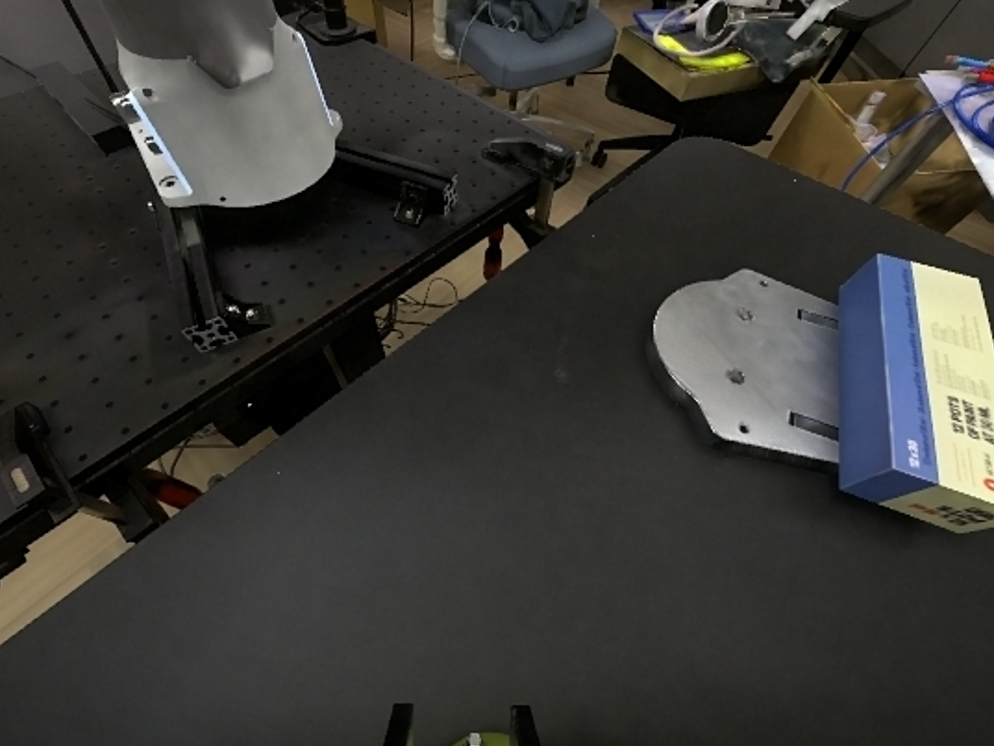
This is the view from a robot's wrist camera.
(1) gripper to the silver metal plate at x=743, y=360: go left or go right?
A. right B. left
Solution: A
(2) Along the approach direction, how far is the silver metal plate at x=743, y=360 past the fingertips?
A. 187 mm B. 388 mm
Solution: A
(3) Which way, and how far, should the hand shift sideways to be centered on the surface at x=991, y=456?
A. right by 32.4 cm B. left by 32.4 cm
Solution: A
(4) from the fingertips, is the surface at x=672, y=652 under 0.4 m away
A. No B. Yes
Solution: B
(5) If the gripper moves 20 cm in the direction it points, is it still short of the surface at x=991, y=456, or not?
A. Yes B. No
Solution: B
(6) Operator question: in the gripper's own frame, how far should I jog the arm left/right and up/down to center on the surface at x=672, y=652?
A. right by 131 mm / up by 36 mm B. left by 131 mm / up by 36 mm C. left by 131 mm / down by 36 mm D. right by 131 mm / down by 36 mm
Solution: D
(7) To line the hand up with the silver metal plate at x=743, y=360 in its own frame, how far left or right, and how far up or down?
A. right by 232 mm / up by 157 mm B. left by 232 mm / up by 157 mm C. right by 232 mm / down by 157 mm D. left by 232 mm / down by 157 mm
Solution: A
